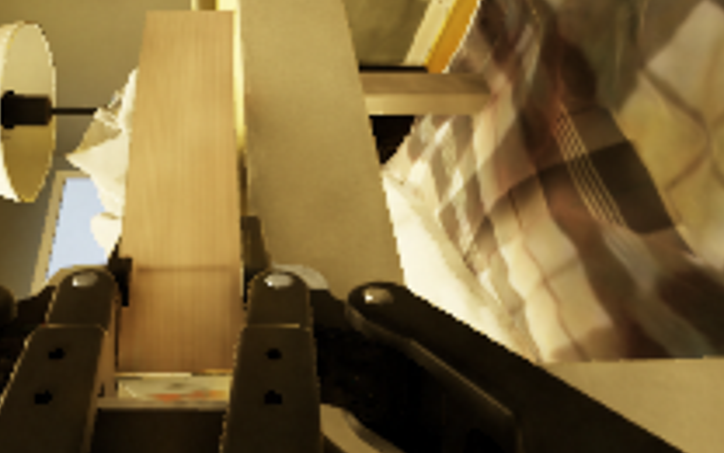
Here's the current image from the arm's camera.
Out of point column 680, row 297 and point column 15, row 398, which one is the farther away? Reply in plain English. Point column 680, row 297 is deeper.
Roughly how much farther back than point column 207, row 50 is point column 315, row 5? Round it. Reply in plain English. 8cm, approximately.
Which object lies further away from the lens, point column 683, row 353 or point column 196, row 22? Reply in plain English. Point column 683, row 353 is deeper.
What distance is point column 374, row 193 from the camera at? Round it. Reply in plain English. 19cm or so.
